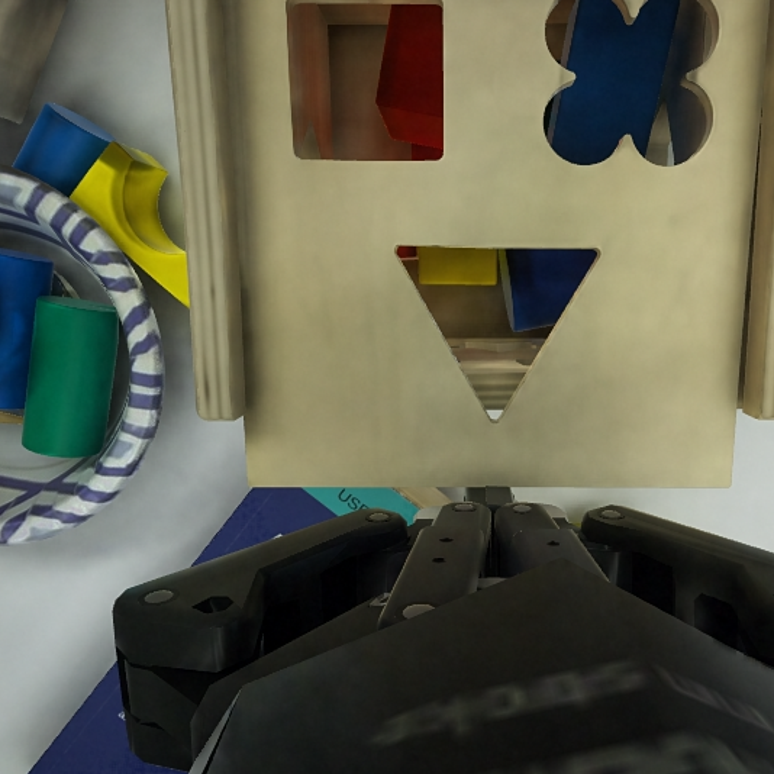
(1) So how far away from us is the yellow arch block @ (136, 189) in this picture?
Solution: The camera is separated from the yellow arch block @ (136, 189) by 267 millimetres.
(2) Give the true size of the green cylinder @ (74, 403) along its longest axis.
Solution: Along its longest axis, the green cylinder @ (74, 403) measures 64 millimetres.
